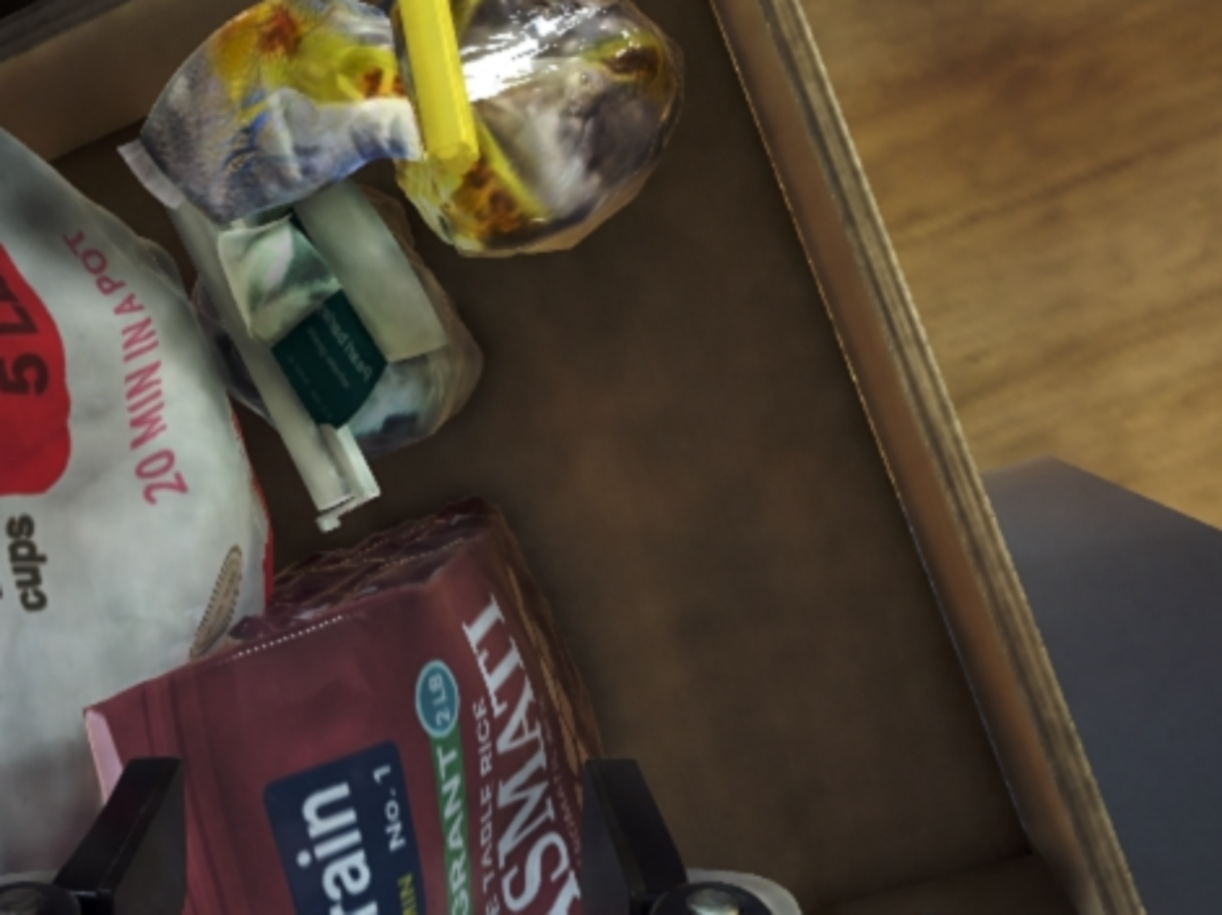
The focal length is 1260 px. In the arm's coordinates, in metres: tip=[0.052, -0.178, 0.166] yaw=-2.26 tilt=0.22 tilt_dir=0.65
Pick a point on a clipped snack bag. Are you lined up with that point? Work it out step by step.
Clipped snack bag: at (289, 89)
Spot straight below the gripper: (567, 530)
Error right in the picture ≈ -0.049 m
Error up in the picture ≈ 0.116 m
Picture right, in the arm's axes = (cos(yaw), sin(yaw)) = (cos(-2.26), sin(-2.26)) = (-0.636, -0.772)
Picture up, in the arm's axes = (-sin(yaw), cos(yaw)) = (0.772, -0.636)
Move = error right * picture right + error up * picture up = -0.049 * (-0.636, -0.772) + 0.116 * (0.772, -0.636) = (0.121, -0.036) m
Goal = tip + move = (0.052, -0.178) + (0.121, -0.036) = (0.173, -0.214) m
Length of the move = sqrt(0.121^2 + (-0.036)^2) = 0.126 m
Lined up (within 0.02 m)? 0.126 >= 0.02, so no
